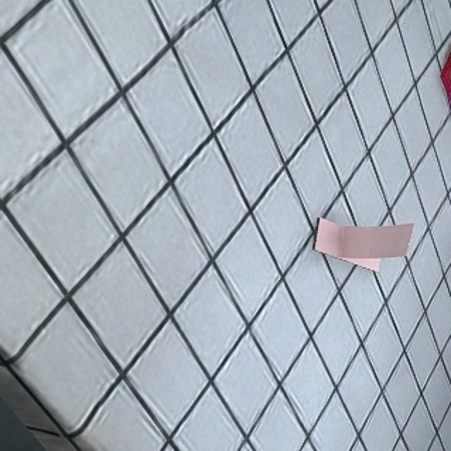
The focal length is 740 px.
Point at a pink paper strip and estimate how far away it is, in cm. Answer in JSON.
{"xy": [344, 246], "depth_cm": 43.2}
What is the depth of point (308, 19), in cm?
40.0
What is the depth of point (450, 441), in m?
0.585
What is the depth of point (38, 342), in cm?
28.9
